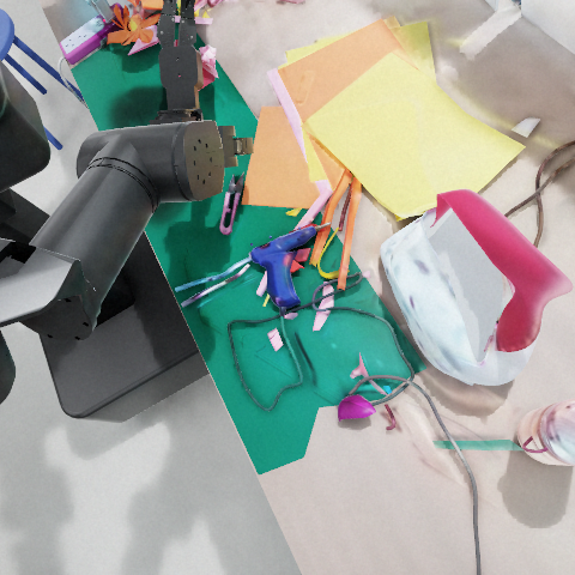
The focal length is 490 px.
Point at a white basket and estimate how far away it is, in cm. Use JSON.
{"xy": [468, 328], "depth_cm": 69.6}
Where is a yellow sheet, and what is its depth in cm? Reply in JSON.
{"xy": [393, 121], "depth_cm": 82.8}
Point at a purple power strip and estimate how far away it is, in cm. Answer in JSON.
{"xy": [91, 37], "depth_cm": 108.8}
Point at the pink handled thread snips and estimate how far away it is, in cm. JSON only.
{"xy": [237, 192], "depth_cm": 87.8}
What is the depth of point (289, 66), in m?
0.933
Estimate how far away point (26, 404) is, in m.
1.753
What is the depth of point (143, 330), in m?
1.345
